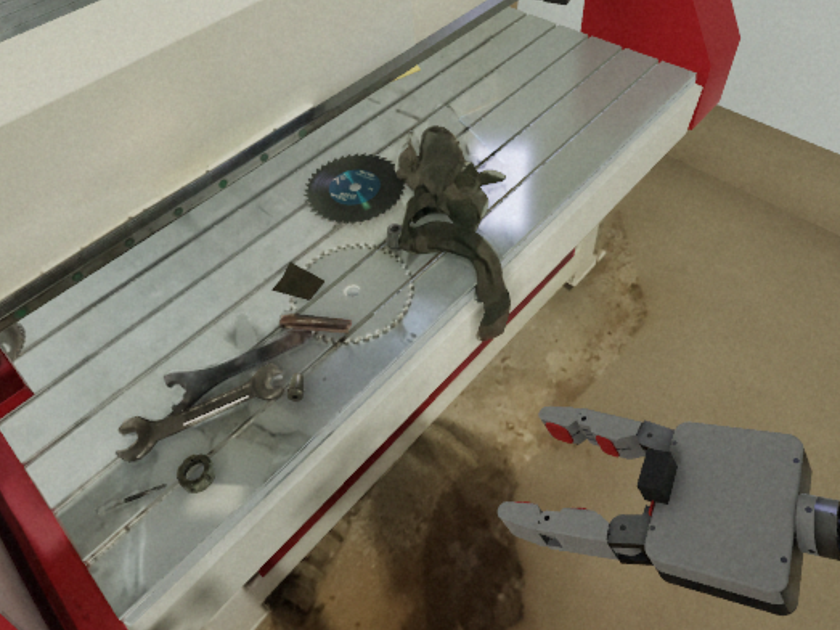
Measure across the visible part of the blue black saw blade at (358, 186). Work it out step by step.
Physical size: about 17.9 cm
Endpoints: (310, 211), (394, 169)
Size in pixels = sqrt((394 - 310)^2 + (211 - 169)^2) = 94 px
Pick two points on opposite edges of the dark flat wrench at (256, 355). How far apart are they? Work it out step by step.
Physical size: about 19.4 cm
Endpoints: (183, 388), (311, 331)
Size in pixels = sqrt((311 - 183)^2 + (388 - 331)^2) = 140 px
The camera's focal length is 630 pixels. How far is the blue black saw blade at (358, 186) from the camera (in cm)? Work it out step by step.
Depth = focal length * physical size / size in pixels = 630 * 17.9 / 94 = 120.0 cm
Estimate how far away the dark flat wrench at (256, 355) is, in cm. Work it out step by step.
Depth = focal length * physical size / size in pixels = 630 * 19.4 / 140 = 87.3 cm
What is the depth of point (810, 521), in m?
0.51
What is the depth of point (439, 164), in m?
1.12
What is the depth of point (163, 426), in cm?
84.7
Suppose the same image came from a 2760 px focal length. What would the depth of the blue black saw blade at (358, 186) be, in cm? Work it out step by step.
Depth = focal length * physical size / size in pixels = 2760 * 17.9 / 94 = 525.6 cm
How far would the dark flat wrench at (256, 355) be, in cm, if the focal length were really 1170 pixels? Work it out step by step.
Depth = focal length * physical size / size in pixels = 1170 * 19.4 / 140 = 162.1 cm
